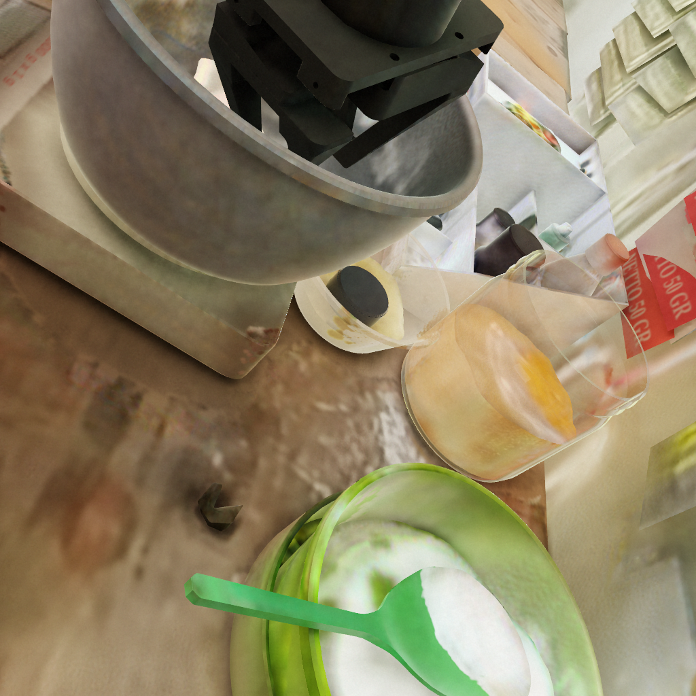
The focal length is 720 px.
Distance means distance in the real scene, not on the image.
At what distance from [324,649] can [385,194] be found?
7.34 inches

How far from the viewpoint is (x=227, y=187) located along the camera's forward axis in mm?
256

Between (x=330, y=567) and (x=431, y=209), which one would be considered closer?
(x=431, y=209)

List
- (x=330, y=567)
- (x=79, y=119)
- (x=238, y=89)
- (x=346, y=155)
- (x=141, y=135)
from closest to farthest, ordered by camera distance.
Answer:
(x=141, y=135) → (x=79, y=119) → (x=238, y=89) → (x=330, y=567) → (x=346, y=155)

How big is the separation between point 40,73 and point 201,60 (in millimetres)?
80

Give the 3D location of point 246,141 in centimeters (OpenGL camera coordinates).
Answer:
(-3.3, 6.7, -23.6)

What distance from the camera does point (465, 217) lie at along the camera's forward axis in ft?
1.81

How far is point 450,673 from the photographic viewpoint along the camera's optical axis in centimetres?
30.4

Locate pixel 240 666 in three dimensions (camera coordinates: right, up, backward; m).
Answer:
(-0.043, -0.127, -0.288)

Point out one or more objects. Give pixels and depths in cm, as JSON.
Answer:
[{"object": "green spoon", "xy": [423, 610], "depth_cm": 31.6}]

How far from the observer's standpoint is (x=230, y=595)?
0.723 feet

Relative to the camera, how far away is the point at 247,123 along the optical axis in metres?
0.23

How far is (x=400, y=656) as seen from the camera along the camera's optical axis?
27.4cm

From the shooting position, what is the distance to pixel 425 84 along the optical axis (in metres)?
0.29

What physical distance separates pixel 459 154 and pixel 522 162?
24.0 cm

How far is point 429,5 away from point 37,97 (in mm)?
207

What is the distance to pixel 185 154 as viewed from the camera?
9.84 inches

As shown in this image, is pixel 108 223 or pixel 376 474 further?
pixel 108 223
